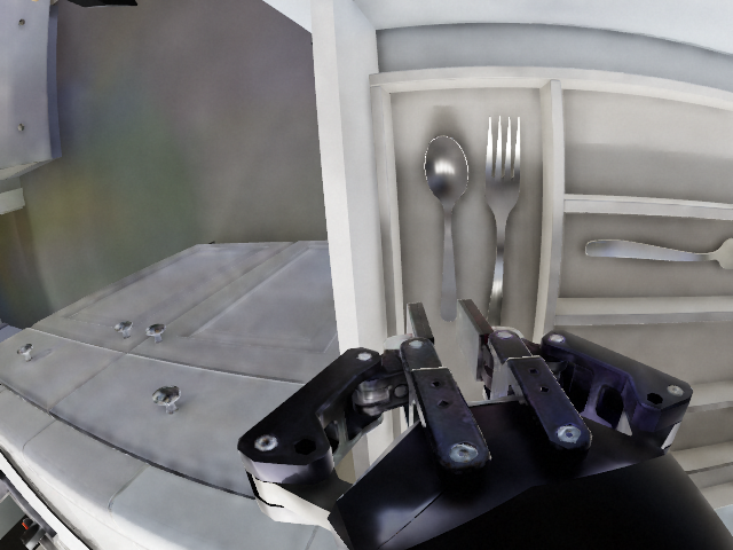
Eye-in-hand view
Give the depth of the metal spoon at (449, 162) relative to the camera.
9.2 inches
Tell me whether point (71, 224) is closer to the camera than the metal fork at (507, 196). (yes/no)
no
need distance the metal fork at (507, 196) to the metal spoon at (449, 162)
1.8 inches
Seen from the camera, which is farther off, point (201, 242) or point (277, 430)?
point (201, 242)
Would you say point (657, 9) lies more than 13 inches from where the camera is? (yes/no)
no
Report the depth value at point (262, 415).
12.8 inches
